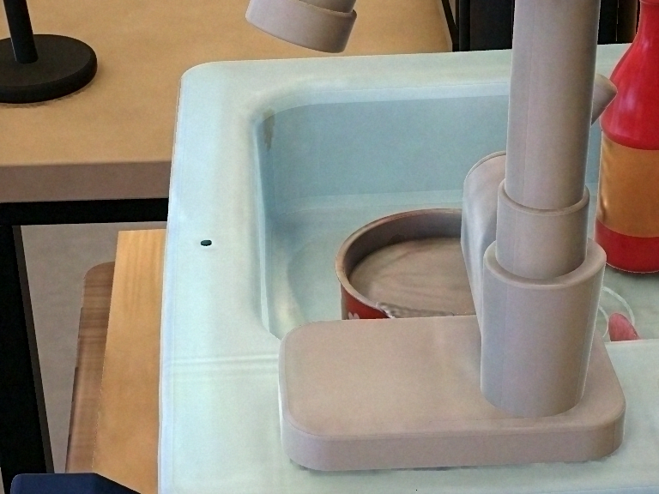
- Which is nearer in depth, the spot at 385,13 or the spot at 215,207? Reply in plain English.
- Out of the spot at 385,13 and the spot at 215,207, closest to the camera is the spot at 215,207.
- Which is nearer in depth, the spot at 398,80 or the spot at 404,248? Reply in plain English.
- Out of the spot at 398,80 and the spot at 404,248, closest to the camera is the spot at 404,248.
- Which is nearer in depth, the spot at 8,206 or the spot at 354,281? Reply in plain English.
- Out of the spot at 8,206 and the spot at 354,281, closest to the camera is the spot at 354,281.
- Guess how far the spot at 301,123 is from the lens. Use millimeters. Reply in plain English.
- The spot at 301,123 appears at a camera distance of 625mm.
- distance from the spot at 385,13 to the spot at 398,80? Use millimeters. Reply in plain English.
- The Euclidean distance from the spot at 385,13 to the spot at 398,80 measures 346mm.
- Roughly how far is the spot at 301,123 from the spot at 354,281 in the actual scene? Use millimeters. Reply in plain English.
- As the crow flies, the spot at 301,123 to the spot at 354,281 is 123mm.
